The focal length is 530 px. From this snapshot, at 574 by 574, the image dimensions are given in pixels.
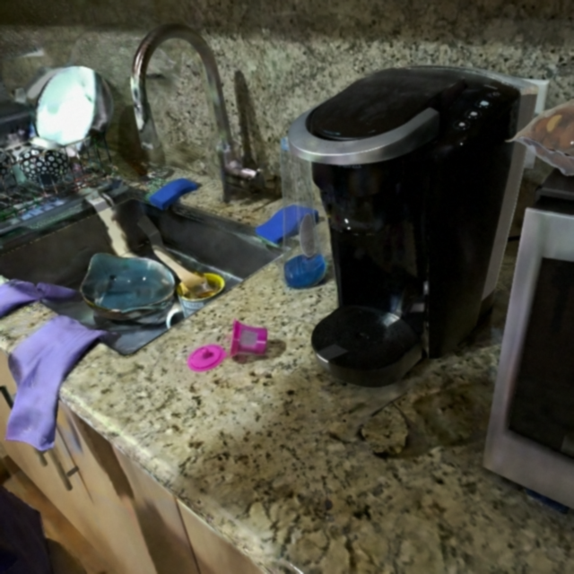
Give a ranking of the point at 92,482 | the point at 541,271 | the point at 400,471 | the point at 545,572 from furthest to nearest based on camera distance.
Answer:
the point at 92,482 > the point at 400,471 > the point at 545,572 > the point at 541,271

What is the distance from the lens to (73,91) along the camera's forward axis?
47.82 inches

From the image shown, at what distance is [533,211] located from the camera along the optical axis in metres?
0.342

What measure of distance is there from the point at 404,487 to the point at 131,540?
657mm

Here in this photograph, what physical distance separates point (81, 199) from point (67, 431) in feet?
1.763

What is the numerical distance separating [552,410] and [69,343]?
606 mm

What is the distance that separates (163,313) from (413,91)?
0.679m

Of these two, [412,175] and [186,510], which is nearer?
[412,175]

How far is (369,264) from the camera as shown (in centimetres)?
67.5

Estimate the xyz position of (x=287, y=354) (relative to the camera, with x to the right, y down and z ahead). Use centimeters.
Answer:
(0.1, 8.8, 69.0)

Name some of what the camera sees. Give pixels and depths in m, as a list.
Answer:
- teal bowl (116,285): 1.122 m
- wooden spatula (191,276): 0.974 m
- black coffeemaker (369,152): 0.459 m
- dish rack (78,182): 1.299 m
- purple cloth (61,345): 0.740 m

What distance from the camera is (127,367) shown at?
2.294 ft

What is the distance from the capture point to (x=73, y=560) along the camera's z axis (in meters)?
0.698

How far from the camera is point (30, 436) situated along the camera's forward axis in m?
0.696

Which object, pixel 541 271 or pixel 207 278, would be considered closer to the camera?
pixel 541 271

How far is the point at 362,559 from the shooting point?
455 millimetres

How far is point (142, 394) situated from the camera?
2.144 feet

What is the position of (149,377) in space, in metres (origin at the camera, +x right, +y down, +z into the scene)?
(-0.175, 0.115, 0.679)
